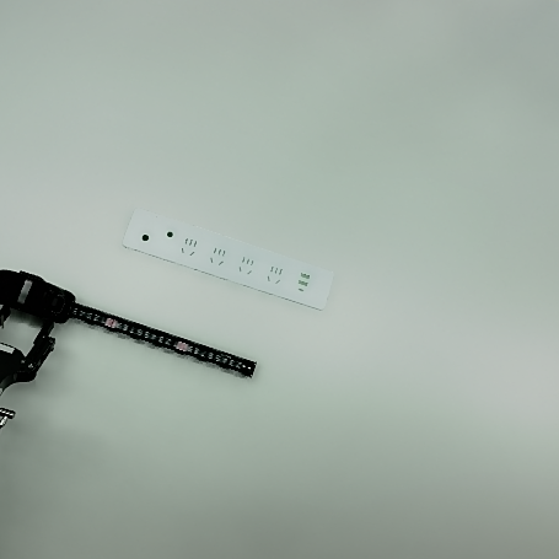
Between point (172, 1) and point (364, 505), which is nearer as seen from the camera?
point (364, 505)

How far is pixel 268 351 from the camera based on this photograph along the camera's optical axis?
31.15 inches

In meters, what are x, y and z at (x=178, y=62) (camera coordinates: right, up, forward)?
(-0.150, 0.325, 0.848)

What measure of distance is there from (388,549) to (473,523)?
0.125 meters

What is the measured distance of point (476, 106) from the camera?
2.932ft

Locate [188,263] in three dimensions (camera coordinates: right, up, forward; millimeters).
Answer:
(-127, 22, 794)

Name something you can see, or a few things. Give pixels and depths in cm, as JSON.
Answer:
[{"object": "white power strip", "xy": [146, 241], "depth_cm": 79.3}]

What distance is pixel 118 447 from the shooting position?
748mm

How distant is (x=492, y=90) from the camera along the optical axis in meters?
0.902

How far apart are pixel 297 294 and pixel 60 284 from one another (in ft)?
1.063

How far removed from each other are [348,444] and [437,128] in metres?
0.495

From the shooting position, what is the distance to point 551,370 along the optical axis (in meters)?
0.834

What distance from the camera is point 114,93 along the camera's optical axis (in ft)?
2.718

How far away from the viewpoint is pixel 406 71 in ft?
2.919

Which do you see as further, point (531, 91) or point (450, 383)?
point (531, 91)

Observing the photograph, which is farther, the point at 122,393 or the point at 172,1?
the point at 172,1

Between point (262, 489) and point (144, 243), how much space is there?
369 mm

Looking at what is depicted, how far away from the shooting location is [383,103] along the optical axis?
0.876 metres
